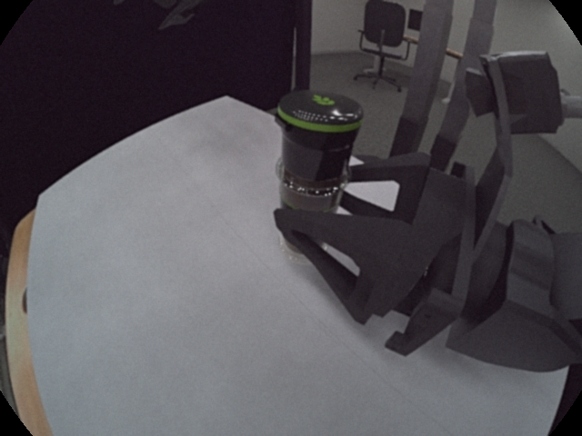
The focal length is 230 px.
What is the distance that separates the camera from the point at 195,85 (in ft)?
3.491

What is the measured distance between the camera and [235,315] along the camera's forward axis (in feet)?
0.568

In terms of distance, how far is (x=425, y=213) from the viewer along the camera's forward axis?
8.5 centimetres

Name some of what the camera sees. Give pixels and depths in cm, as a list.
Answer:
- dark cylindrical container (319,182): 11.2 cm

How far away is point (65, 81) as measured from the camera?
555mm

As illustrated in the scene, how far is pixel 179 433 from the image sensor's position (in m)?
0.104

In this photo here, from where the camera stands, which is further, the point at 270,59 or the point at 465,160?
the point at 465,160

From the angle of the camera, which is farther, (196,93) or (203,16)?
(196,93)

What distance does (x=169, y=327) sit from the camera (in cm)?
16.2

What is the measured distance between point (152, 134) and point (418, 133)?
0.575 m

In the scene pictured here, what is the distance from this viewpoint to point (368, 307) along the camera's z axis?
98mm

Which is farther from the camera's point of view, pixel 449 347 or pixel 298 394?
pixel 298 394

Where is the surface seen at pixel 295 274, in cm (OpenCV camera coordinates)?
(0.4, 4.9, 19.9)

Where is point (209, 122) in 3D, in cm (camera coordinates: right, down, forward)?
(-15.5, -18.3, 40.0)

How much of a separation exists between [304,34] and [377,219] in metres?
1.513

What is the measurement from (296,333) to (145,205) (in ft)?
0.768

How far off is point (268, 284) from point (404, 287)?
0.443ft

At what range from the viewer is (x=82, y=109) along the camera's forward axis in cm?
70.1
